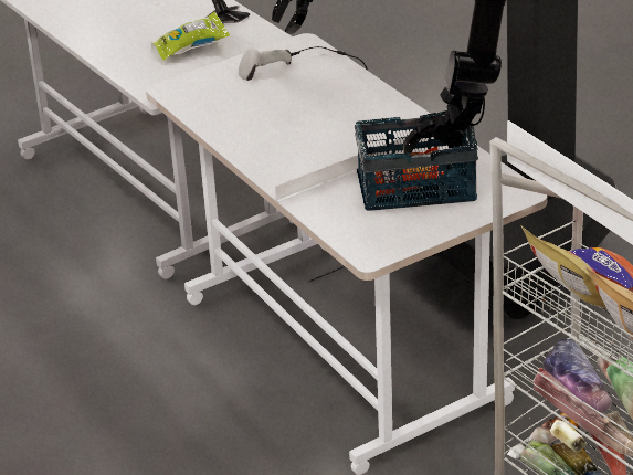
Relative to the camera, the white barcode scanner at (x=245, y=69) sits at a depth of 5.04 meters.
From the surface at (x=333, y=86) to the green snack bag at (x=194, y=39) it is 0.54 meters.
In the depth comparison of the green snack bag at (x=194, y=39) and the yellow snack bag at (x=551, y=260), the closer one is the yellow snack bag.
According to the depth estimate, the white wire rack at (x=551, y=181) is 3.50 meters from the camera.
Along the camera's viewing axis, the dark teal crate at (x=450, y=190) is 4.42 meters out.
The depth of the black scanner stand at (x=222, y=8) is 5.45 meters.
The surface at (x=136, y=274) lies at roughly 5.55 meters from the camera.
